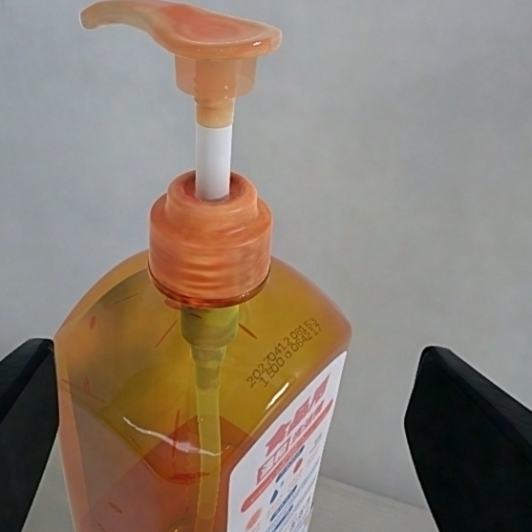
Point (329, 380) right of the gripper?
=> Yes
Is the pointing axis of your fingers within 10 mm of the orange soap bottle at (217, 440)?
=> No
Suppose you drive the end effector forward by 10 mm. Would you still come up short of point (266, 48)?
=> Yes
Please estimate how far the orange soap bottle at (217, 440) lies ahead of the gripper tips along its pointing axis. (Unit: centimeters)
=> Still 1.4 cm.
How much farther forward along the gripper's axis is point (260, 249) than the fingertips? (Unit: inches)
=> Still 1.5 in.
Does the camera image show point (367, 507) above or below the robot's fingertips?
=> Point (367, 507) appears below the robot's fingertips in the camera image.
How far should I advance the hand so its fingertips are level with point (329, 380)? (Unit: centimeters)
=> 5.1 cm in the pointing direction.
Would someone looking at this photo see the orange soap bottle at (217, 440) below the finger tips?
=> Yes.
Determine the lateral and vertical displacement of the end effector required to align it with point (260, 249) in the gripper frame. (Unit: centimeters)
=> Move 0.7 cm to the right and 1.3 cm up.
